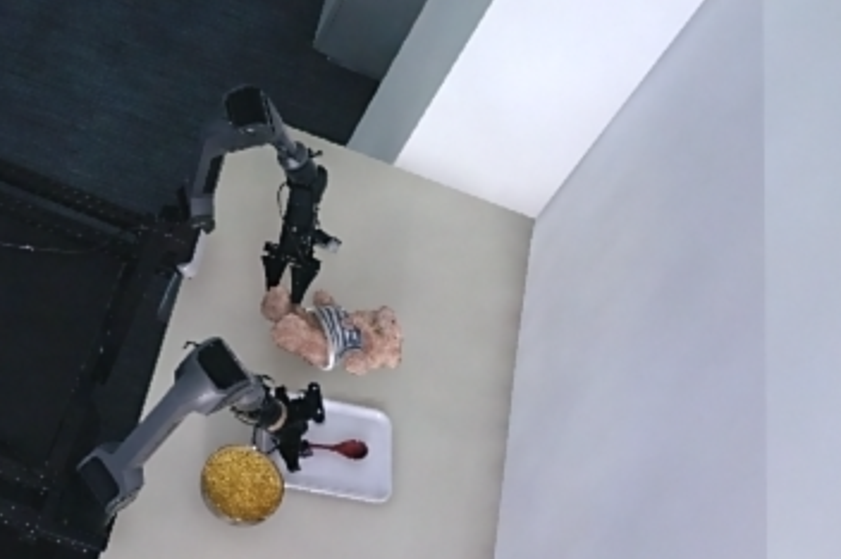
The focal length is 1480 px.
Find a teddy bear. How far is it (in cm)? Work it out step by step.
Pixel: (354, 342)
Edges: (260, 313), (401, 350)
Size in pixels = sqrt((401 - 260)^2 + (350 - 313)^2) = 146 px
Real size: about 28.1 cm
Distance from the camera = focal length * real size / size in pixels = 1480 * 28.1 / 146 = 284.8 cm
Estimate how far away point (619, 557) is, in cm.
222.3
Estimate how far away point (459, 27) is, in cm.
302.6
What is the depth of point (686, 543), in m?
2.04
